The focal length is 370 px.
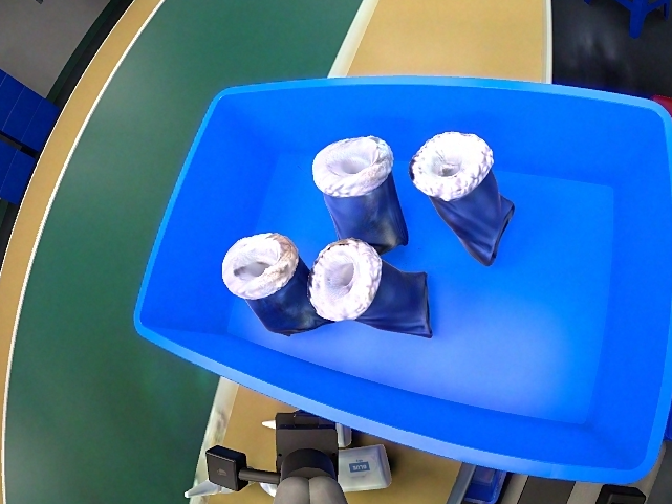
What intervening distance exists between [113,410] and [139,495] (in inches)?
7.84

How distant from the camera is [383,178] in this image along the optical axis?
38.6 centimetres

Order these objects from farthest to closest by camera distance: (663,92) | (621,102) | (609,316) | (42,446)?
(663,92) > (42,446) > (609,316) > (621,102)

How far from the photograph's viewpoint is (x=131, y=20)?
1296mm

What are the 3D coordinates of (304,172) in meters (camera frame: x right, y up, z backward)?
(-0.054, 0.135, -0.616)

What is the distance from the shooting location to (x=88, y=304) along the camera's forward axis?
2.645 ft

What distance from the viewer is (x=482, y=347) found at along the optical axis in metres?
0.436

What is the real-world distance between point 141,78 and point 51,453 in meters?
1.222

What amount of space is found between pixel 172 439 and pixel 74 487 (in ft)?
1.661

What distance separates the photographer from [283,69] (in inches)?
29.10

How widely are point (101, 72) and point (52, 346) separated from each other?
110.6cm

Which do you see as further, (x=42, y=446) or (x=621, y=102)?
(x=42, y=446)

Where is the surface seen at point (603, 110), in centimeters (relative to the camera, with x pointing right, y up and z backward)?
(27.9, 14.7, -29.5)

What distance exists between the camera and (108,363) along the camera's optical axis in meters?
0.722

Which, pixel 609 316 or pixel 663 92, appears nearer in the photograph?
pixel 609 316

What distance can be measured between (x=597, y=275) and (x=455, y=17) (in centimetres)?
54.8

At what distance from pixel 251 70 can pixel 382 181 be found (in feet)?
1.924

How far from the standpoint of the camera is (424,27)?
2.034ft

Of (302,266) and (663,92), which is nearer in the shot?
(302,266)

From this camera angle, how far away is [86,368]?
0.755m

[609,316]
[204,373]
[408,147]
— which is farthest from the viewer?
[204,373]

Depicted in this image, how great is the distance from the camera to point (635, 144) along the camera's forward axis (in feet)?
1.036

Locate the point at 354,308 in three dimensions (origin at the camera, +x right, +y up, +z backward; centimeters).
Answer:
(1.7, -5.3, -34.4)
